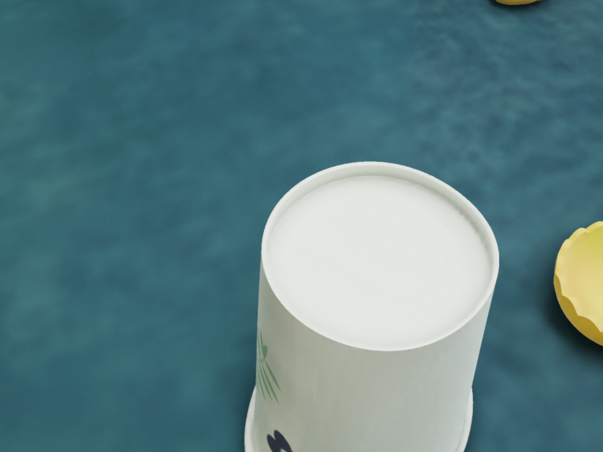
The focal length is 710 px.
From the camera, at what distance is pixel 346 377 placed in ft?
0.495

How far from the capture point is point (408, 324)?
15.1 centimetres

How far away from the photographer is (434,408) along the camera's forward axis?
0.567 ft

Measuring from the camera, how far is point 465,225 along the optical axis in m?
0.168

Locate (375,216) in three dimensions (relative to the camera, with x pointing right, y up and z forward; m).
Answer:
(0.018, 0.002, 0.170)

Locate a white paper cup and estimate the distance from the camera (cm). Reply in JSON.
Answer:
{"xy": [350, 309], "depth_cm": 15.4}

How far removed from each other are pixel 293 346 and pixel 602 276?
0.460 feet

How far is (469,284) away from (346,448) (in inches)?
2.04

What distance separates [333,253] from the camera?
0.535 feet

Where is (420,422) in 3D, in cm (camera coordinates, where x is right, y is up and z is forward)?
(2.9, -4.8, 17.5)

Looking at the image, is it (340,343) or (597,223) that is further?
(597,223)

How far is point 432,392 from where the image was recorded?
0.164m

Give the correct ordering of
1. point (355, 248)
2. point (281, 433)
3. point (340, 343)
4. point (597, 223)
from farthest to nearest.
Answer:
point (597, 223), point (281, 433), point (355, 248), point (340, 343)

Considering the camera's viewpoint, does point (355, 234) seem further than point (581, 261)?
No

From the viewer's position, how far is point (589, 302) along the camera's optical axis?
0.241m

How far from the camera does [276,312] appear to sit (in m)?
0.155
